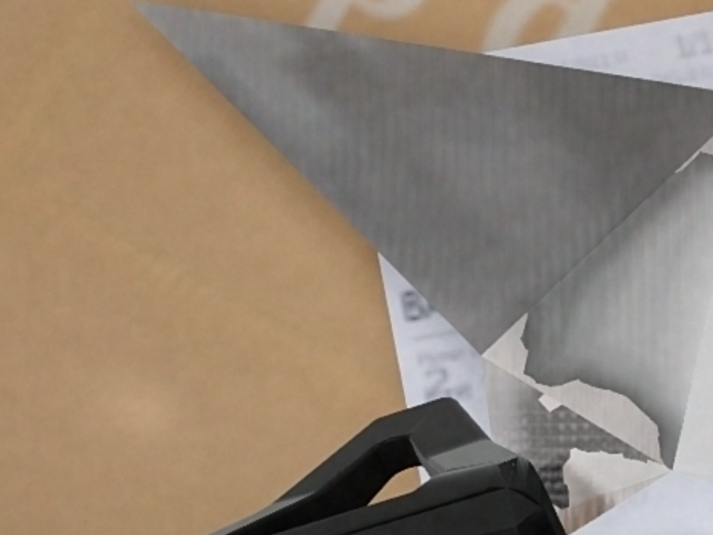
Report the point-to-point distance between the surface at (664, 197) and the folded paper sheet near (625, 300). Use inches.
1.2
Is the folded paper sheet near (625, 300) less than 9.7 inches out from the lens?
No.
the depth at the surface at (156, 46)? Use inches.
19.3
